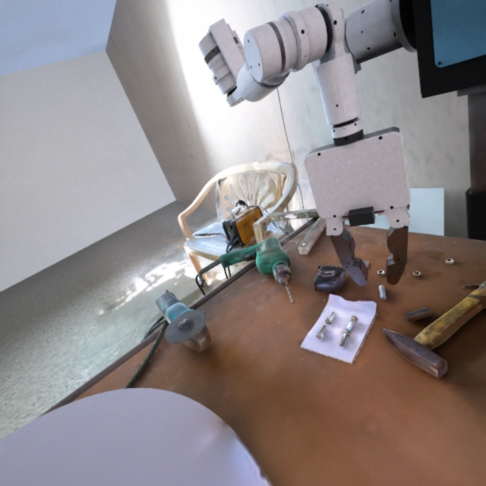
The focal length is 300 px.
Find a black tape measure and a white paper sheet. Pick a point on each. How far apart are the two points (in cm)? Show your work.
Black tape measure: at (329, 281), depth ~ 67.2 cm
White paper sheet: at (329, 334), depth ~ 57.3 cm
Gap in the image plane ~ 9.5 cm
Depth gap = 67.2 - 57.3 = 9.9 cm
Distance = sqrt(gap in the image plane**2 + depth gap**2) = sqrt(9.5**2 + 9.9**2) = 13.7 cm
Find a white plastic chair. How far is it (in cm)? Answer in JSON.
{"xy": [206, 242], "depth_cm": 215.5}
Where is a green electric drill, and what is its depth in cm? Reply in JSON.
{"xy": [272, 258], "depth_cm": 78.8}
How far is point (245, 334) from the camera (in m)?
0.658
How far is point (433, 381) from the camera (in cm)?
43.1
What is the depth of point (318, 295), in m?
0.687
